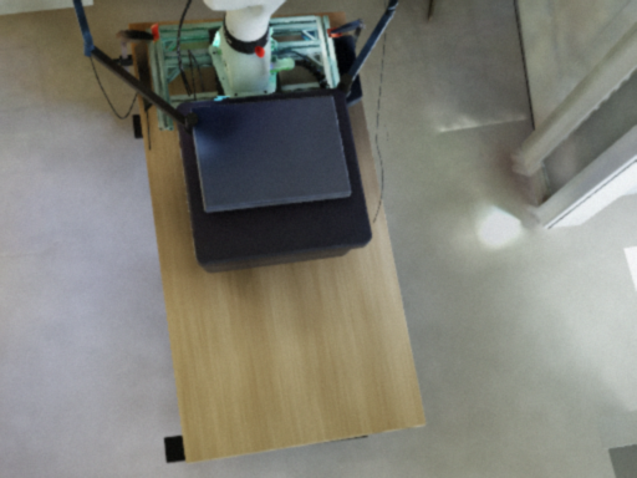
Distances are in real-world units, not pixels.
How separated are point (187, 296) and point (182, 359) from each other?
0.158 meters

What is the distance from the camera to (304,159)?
7.832 ft

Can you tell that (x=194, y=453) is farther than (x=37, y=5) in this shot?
No

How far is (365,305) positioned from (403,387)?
23.1 centimetres

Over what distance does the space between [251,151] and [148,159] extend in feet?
1.123

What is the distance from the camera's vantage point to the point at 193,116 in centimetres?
235.3

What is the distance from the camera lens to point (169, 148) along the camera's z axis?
8.459 ft

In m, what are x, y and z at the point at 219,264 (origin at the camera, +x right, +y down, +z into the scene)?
(-0.236, 0.061, 2.338)

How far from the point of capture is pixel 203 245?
91.59 inches

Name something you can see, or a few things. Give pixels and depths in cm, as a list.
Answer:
- dark rectangular panel [264, 157]: 237.0 cm

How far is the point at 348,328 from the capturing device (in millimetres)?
2507

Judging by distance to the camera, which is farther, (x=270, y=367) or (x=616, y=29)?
(x=616, y=29)

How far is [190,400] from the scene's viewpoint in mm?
2398

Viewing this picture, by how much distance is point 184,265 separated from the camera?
2493 mm

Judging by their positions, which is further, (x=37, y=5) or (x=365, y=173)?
(x=37, y=5)

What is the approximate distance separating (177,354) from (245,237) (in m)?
0.347

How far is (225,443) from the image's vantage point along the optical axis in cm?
238.0

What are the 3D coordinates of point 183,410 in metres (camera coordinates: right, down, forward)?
(-0.329, 0.417, 2.388)
